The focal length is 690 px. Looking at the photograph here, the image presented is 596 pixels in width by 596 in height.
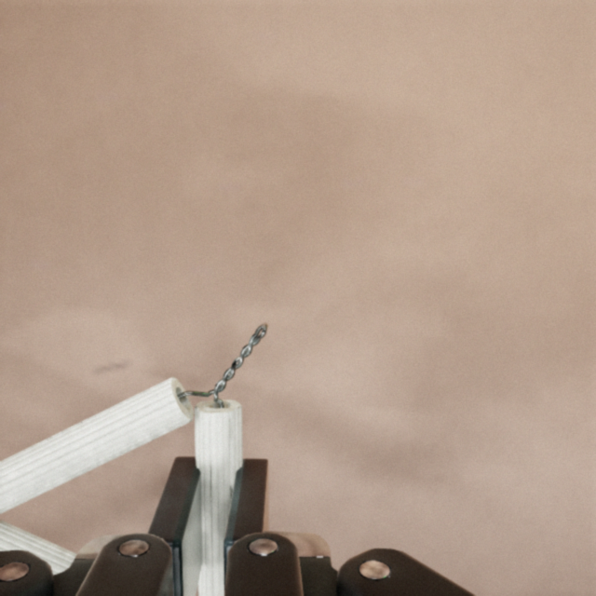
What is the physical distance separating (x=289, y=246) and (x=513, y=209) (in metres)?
0.065

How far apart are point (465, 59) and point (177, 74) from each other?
7.9cm

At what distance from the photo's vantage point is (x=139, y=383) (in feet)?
0.665

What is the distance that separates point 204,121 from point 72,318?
68 millimetres

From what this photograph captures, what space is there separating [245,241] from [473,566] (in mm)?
124

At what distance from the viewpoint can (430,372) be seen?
0.204 m

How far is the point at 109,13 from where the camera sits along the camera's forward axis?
18.4cm

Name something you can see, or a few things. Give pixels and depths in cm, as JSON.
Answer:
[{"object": "white clay triangle", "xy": [127, 430], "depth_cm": 14.6}]

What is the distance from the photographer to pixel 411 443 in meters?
0.207

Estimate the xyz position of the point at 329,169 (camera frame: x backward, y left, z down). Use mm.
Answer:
(-192, -9, -36)

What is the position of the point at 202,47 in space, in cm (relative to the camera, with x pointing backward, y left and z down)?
(-18.6, 2.6, -6.8)

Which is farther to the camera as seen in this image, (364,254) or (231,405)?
(364,254)

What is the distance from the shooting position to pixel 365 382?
204 mm

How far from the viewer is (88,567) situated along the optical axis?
0.119 metres

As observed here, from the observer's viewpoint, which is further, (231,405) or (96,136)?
(96,136)

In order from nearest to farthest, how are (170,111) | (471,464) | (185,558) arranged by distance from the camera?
(185,558), (170,111), (471,464)

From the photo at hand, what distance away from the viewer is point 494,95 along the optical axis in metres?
0.190

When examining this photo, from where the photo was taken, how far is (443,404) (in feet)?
0.674
